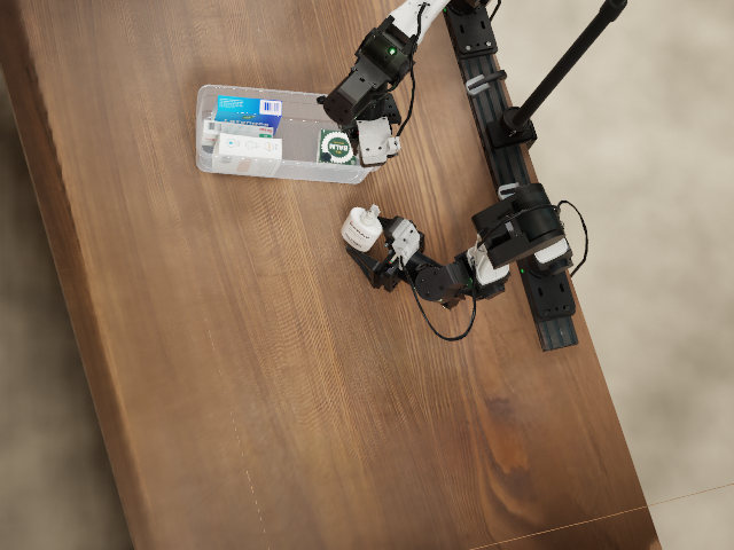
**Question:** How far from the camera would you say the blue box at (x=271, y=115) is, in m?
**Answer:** 3.96 m.

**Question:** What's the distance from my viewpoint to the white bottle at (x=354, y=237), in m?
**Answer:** 3.97 m.

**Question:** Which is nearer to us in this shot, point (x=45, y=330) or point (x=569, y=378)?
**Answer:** Point (x=569, y=378).

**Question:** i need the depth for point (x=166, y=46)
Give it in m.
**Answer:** 4.05 m.

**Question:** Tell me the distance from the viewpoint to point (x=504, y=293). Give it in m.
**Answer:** 4.04 m.

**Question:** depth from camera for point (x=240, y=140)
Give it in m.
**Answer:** 3.94 m.

